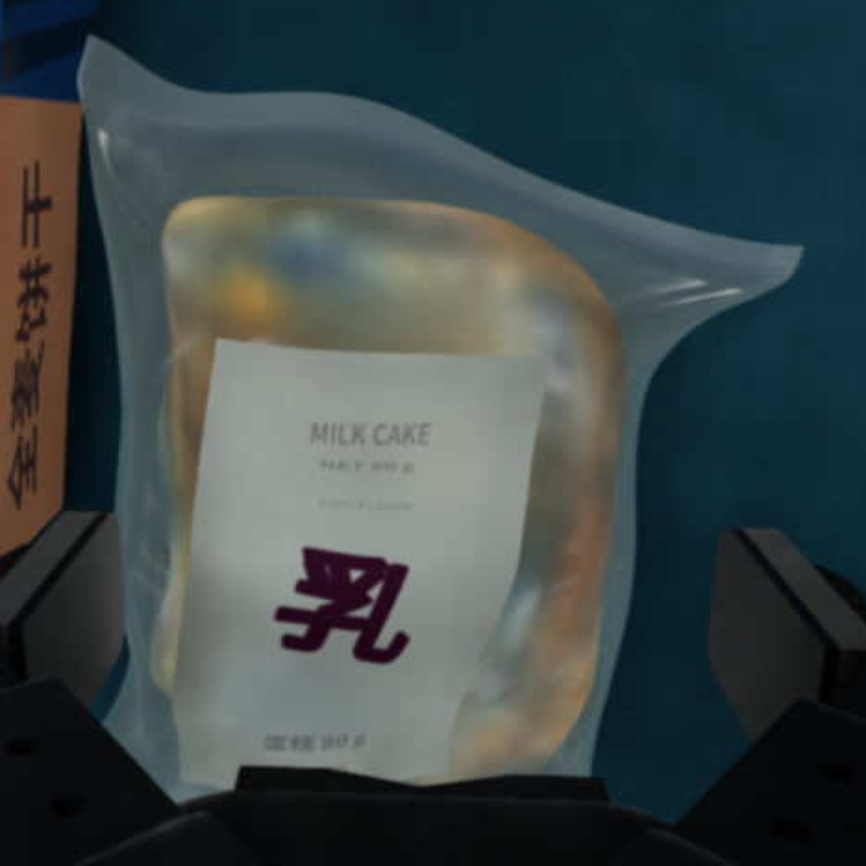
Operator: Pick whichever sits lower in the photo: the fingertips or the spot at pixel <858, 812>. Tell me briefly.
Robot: In the photo, the spot at pixel <858, 812> appears lower than the fingertips.
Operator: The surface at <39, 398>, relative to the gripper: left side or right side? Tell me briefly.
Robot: Left, I think.
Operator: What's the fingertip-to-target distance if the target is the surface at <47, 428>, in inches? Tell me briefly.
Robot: Approximately 2.8 inches.
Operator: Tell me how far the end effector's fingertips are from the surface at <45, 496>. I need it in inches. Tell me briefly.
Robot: Roughly 2.8 inches.
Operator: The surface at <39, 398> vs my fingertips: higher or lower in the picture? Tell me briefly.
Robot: In the picture, the surface at <39, 398> appears higher than the fingertips.
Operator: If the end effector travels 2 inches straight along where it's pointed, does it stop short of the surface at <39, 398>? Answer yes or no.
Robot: no
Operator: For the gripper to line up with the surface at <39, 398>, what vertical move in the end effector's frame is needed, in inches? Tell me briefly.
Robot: Approximately 0.7 inches up.
